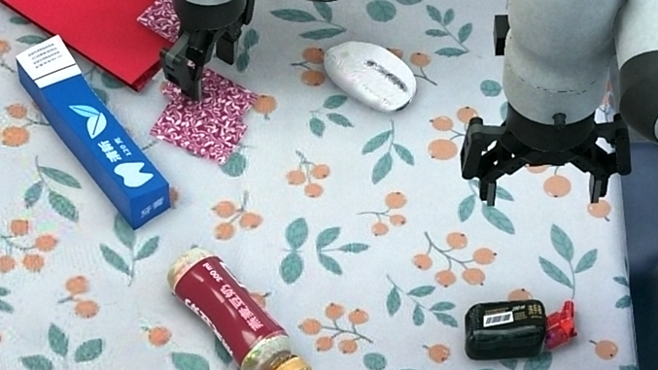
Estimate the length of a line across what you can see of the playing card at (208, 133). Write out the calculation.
Actual size: about 8.6 cm
Endpoints: (161, 114), (236, 145)
Apparent size = sqrt((236 - 161)^2 + (145 - 114)^2) = 81 px
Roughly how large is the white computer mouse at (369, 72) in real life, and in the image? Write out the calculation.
Actual size: about 10.2 cm
Endpoints: (330, 48), (412, 99)
Apparent size = sqrt((412 - 330)^2 + (99 - 48)^2) = 97 px
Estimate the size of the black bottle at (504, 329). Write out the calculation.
Actual size: about 8.0 cm
Endpoints: (464, 332), (547, 327)
Apparent size = sqrt((547 - 464)^2 + (332 - 327)^2) = 83 px
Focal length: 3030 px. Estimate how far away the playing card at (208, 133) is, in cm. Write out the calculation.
Depth = focal length * actual size / apparent size = 3030 * 8.6 / 81 = 321.7 cm
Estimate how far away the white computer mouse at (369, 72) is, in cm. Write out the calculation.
Depth = focal length * actual size / apparent size = 3030 * 10.2 / 97 = 318.6 cm
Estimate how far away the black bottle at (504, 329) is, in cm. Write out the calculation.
Depth = focal length * actual size / apparent size = 3030 * 8.0 / 83 = 292.0 cm
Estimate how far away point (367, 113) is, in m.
3.13
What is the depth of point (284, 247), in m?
3.04
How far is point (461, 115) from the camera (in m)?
3.13
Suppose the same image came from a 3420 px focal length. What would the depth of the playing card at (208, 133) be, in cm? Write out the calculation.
Depth = focal length * actual size / apparent size = 3420 * 8.6 / 81 = 363.1 cm
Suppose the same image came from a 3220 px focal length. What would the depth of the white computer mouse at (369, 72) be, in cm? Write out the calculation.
Depth = focal length * actual size / apparent size = 3220 * 10.2 / 97 = 338.6 cm
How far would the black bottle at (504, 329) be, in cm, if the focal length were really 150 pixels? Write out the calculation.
Depth = focal length * actual size / apparent size = 150 * 8.0 / 83 = 14.5 cm
